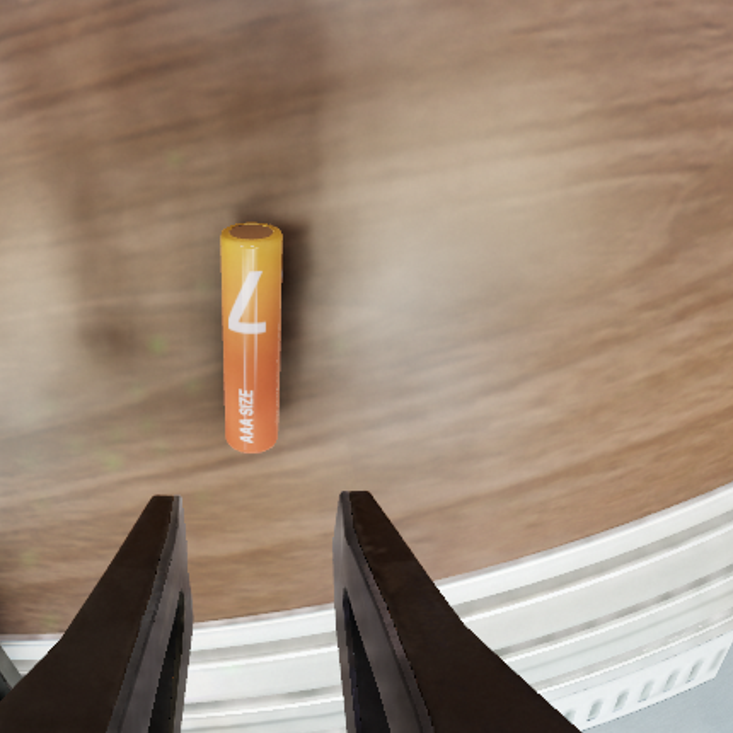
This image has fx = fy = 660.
**distance camera the orange battery at column 253, row 275
Report lengths in cm. Use a full sentence.**
From the lens, the orange battery at column 253, row 275 is about 10.4 centimeters away.

**Say how far point column 149, row 374 is from the orange battery at column 253, row 275. Report lengths in cm. Use a full sentence.**
Measured point to point, point column 149, row 374 and the orange battery at column 253, row 275 are 3.4 centimeters apart.

**does the camera sit more than 22 centimeters from point column 258, row 427**
No.

**What's the distance from my viewpoint to point column 89, row 600? Report lengths in cm. Answer in a sentence.**
The camera's distance to point column 89, row 600 comes out to 6.9 centimeters.

**What's the 3D distance point column 89, row 600 to point column 258, row 427? Report lengths in cm. Use a full sentence.**
The actual distance between point column 89, row 600 and point column 258, row 427 is close to 5.5 centimeters.

**More than 5 centimeters between the camera and point column 592, row 167?**
Yes.

